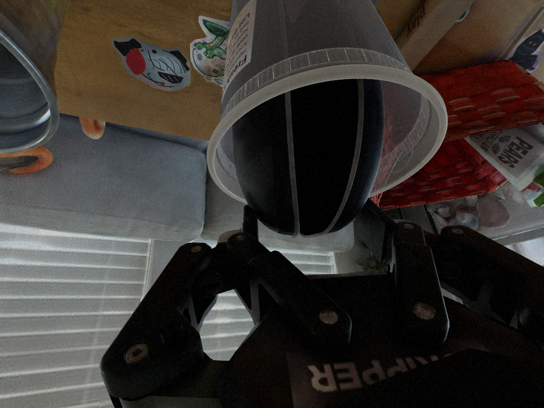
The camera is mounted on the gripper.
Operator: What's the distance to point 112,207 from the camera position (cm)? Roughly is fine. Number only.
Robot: 96
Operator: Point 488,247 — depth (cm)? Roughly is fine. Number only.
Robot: 11
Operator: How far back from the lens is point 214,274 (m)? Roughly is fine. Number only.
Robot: 0.11
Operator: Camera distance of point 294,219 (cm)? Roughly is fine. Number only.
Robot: 14
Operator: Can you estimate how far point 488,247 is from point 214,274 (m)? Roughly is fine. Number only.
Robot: 0.11
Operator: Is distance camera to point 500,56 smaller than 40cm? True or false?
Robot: True.
